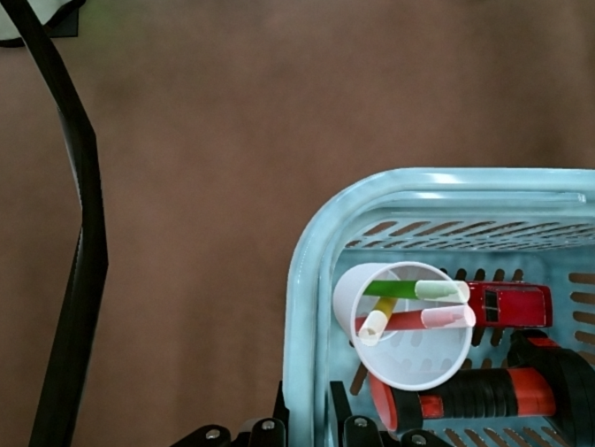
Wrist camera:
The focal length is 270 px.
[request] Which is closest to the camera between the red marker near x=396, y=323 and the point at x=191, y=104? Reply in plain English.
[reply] The red marker near x=396, y=323 is nearer the lens.
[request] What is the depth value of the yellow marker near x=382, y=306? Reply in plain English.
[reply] Close to 0.222 metres.
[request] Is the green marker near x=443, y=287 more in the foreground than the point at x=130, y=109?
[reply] Yes
